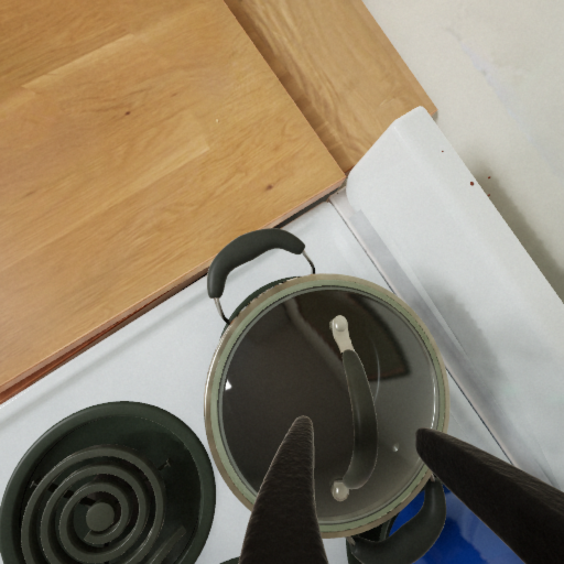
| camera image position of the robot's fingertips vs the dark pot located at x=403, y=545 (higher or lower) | higher |
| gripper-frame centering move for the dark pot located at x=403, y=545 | 5.0 centimetres right / 11.5 centimetres down |
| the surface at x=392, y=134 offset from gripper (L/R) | 6.0 centimetres right |
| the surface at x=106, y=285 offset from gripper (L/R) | 20.9 centimetres left |
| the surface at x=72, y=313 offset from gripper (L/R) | 23.8 centimetres left |
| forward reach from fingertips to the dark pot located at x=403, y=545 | 7.0 centimetres |
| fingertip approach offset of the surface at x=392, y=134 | 10.5 centimetres |
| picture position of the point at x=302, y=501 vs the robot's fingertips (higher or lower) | lower |
